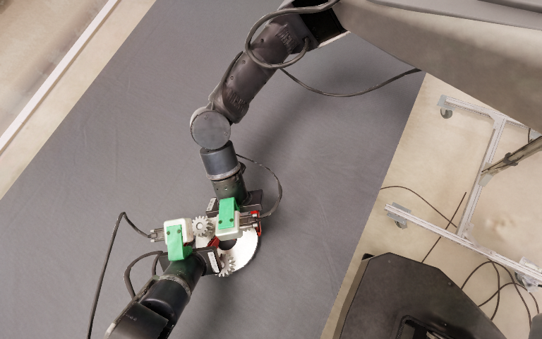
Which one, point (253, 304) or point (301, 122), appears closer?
point (253, 304)

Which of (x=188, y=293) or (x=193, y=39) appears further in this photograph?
(x=193, y=39)

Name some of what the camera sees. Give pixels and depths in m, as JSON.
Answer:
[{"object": "metallic planetary gear", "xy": [224, 258], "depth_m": 0.498}]

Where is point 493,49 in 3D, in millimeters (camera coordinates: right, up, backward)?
(126, 68, -145)

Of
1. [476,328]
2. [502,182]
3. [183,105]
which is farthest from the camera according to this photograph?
[502,182]

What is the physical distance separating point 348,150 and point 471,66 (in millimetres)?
406

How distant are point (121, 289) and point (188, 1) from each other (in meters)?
0.88

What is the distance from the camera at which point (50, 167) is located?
0.71 meters

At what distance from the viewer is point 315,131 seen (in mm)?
608

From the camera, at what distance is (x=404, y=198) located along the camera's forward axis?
1372 millimetres

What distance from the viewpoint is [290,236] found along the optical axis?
21.06 inches

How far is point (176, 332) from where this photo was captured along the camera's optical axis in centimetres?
51.0

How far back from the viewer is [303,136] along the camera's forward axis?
60.8cm

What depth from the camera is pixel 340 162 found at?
1.870ft

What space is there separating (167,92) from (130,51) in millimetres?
237

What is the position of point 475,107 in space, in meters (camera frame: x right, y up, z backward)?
(1.068, 0.323, -1.340)

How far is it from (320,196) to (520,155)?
0.97m

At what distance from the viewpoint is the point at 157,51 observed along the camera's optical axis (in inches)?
31.45
